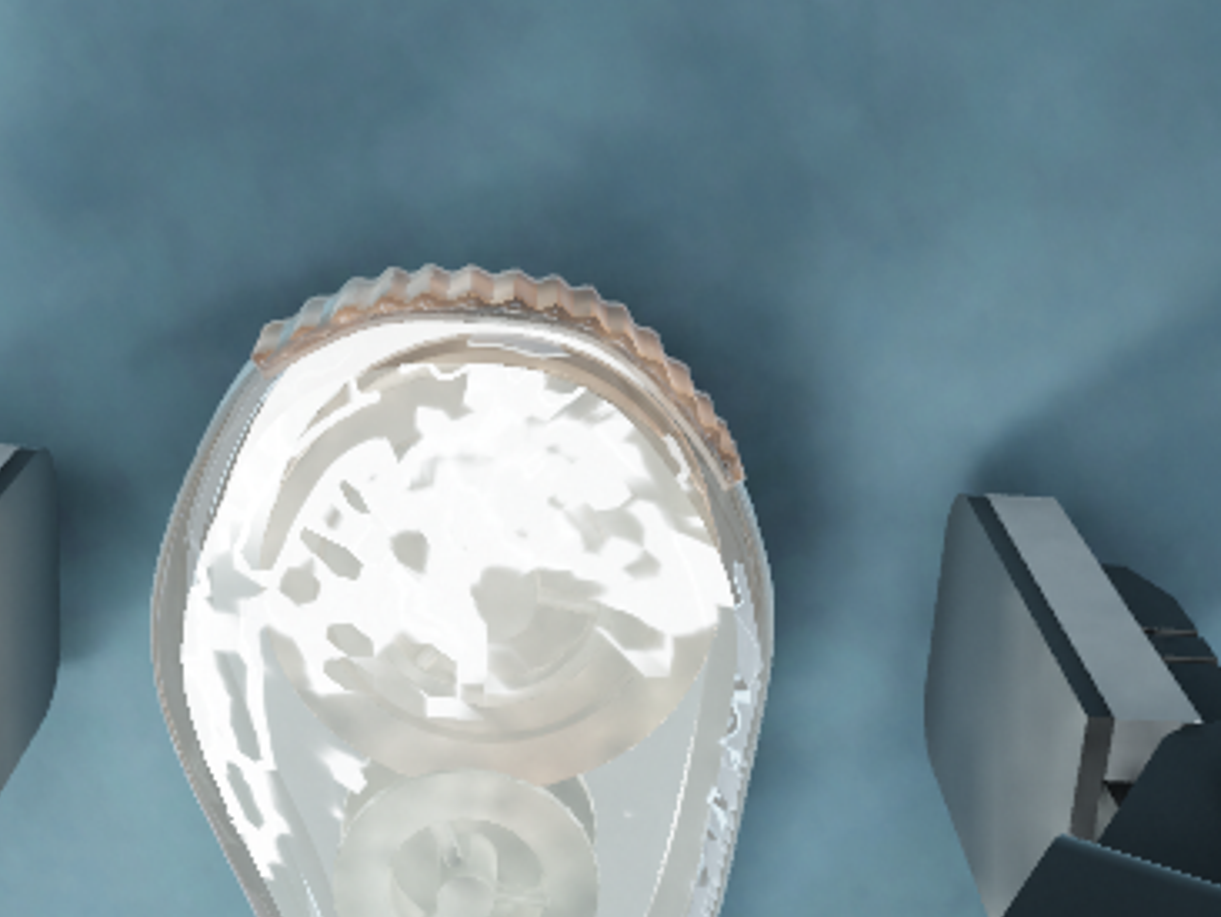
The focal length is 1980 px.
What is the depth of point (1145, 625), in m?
0.134
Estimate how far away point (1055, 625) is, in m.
0.124
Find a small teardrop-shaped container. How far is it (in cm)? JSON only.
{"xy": [525, 571], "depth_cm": 13.5}
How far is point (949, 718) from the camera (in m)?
0.145
